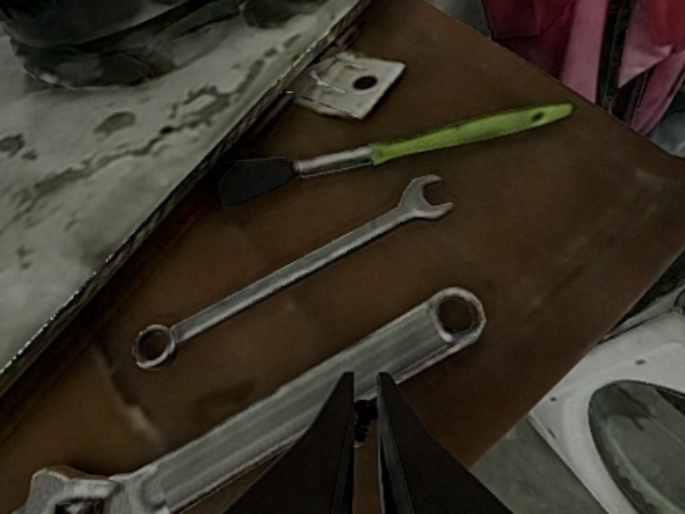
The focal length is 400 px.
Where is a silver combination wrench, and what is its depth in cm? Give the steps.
Location: (309, 265)
Endpoints: (133, 356), (426, 200)
Size in the image = sqrt((426 - 133)^2 + (356 - 200)^2) = 332 px
Real size ≈ 13.0 cm
Depth = focal length * real size / size in the image = 400 * 13.0 / 332 = 15.7 cm
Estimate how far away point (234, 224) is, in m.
0.175
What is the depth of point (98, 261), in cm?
15.3
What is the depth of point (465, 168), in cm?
18.2
